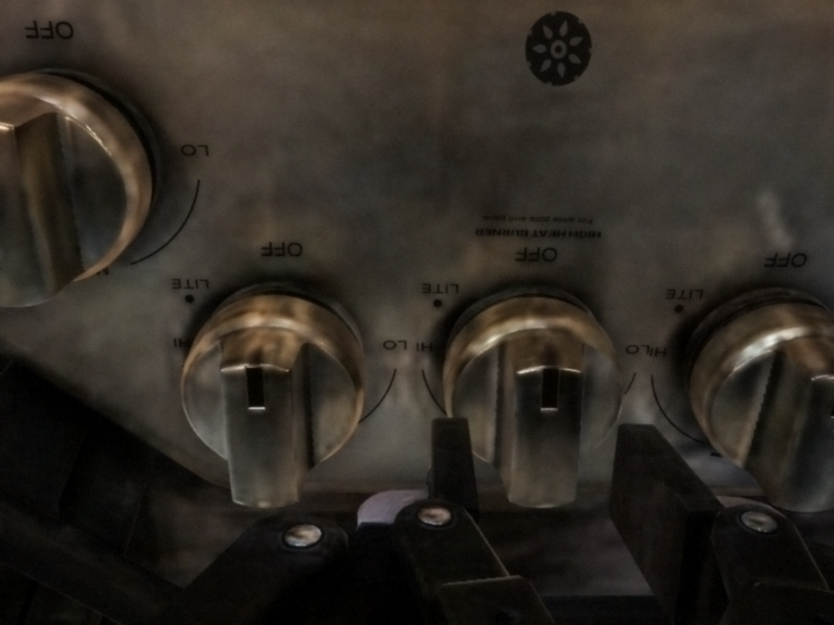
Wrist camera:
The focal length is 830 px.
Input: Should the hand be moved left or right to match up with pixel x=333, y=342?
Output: left
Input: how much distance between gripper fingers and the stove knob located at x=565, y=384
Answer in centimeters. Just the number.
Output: 1.7
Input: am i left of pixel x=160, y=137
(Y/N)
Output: N.
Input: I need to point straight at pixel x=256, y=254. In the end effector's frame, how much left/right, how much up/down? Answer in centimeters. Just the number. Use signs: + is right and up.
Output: (-6.2, 3.3)
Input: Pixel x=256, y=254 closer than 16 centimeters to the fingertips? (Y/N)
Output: Y.
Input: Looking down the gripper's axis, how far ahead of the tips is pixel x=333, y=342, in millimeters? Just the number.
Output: 25
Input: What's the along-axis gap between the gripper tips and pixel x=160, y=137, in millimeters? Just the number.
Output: 40
